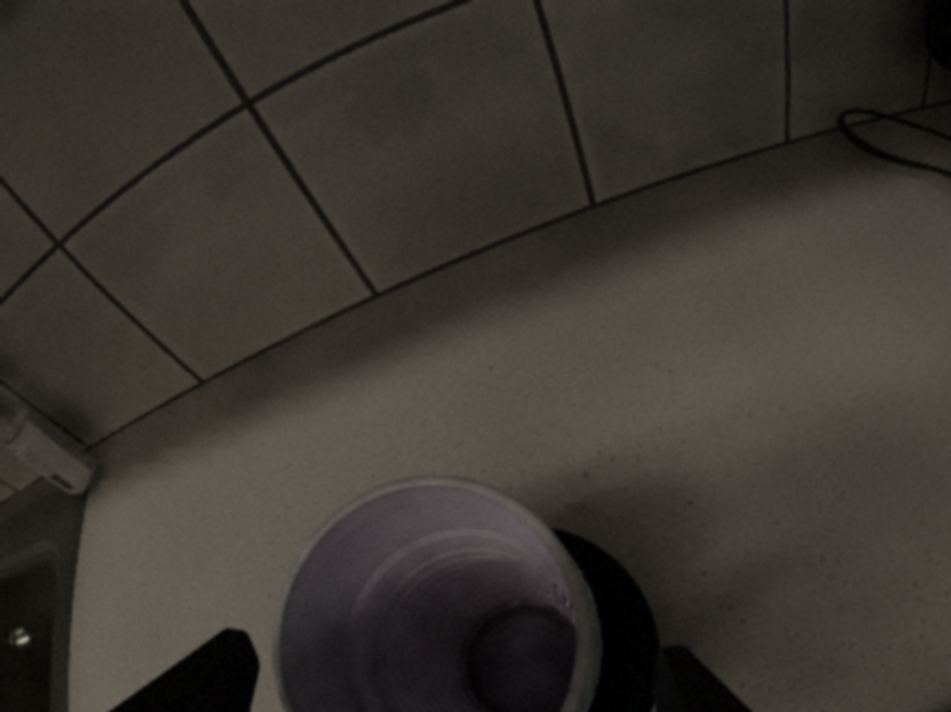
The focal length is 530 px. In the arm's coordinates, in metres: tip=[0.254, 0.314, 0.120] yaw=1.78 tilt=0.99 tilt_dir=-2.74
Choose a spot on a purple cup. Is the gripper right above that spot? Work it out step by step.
Purple cup: at (481, 625)
Spot straight below the gripper: (580, 690)
Gap right in the picture ≈ -0.048 m
Gap up in the picture ≈ 0.033 m
Picture right, in the arm's axes = (cos(yaw), sin(yaw)) = (cos(1.78), sin(1.78)) = (-0.208, 0.978)
Picture up, in the arm's axes = (-sin(yaw), cos(yaw)) = (-0.978, -0.208)
Move = gap right × picture right + gap up × picture up = -0.048 × (-0.208, 0.978) + 0.033 × (-0.978, -0.208) = (-0.022, -0.054) m
New position = tip + move = (0.254, 0.314) + (-0.022, -0.054) = (0.232, 0.260) m
Length of the move = √((-0.022)² + (-0.054)²) = 0.058 m
Lined up (within 0.02 m)? 0.058 ≥ 0.02, so no
